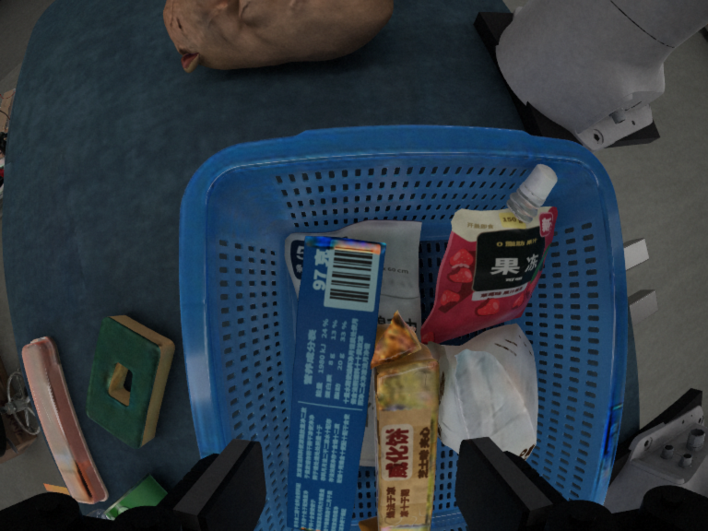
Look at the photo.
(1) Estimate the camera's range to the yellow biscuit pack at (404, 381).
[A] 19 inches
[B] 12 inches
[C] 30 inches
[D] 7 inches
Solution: [D] 7 inches
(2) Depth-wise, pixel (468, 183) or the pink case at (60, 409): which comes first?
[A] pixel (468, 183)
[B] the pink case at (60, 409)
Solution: [A] pixel (468, 183)
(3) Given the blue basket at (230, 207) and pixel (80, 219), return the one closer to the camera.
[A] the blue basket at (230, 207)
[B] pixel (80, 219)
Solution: [A] the blue basket at (230, 207)
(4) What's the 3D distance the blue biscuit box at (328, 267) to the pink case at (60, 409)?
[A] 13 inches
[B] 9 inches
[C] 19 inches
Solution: [A] 13 inches
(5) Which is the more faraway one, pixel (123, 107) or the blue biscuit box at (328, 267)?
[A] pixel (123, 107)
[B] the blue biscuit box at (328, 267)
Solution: [A] pixel (123, 107)
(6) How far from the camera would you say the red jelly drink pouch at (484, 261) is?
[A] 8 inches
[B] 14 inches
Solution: [A] 8 inches
